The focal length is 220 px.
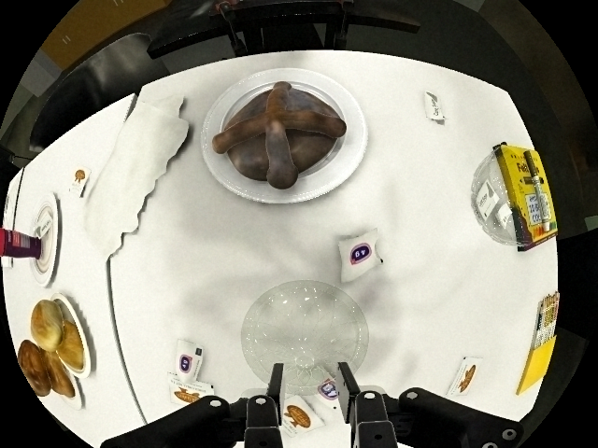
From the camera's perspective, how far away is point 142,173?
21.9 centimetres

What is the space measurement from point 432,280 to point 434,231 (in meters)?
0.054

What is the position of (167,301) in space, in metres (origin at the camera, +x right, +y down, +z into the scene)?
(-0.144, 0.085, 0.197)

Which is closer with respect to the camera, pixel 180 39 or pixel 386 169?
pixel 386 169

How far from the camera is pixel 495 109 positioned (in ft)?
0.810

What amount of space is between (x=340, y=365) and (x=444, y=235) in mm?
189

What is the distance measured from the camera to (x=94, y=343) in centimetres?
18.1

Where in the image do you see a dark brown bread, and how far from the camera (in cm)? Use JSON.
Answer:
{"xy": [264, 134], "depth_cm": 19.5}

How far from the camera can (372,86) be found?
9.55 inches

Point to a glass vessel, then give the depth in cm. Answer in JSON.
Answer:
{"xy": [500, 170], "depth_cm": 20.0}

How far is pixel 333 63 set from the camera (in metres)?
0.250

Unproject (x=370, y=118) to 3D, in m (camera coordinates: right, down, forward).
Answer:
(0.087, -0.130, 0.233)

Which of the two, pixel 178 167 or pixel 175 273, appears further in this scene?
pixel 178 167

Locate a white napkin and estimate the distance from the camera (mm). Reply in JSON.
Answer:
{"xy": [127, 160], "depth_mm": 224}

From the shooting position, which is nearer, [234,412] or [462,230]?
[234,412]

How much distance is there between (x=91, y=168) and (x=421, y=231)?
18.97 inches

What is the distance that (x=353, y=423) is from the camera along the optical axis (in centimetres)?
6.5

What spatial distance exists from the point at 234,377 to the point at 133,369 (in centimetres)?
15.2

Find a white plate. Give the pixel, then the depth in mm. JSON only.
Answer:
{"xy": [54, 210], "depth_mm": 205}

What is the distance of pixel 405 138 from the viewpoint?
0.749ft

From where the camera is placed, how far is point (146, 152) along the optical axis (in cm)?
22.4
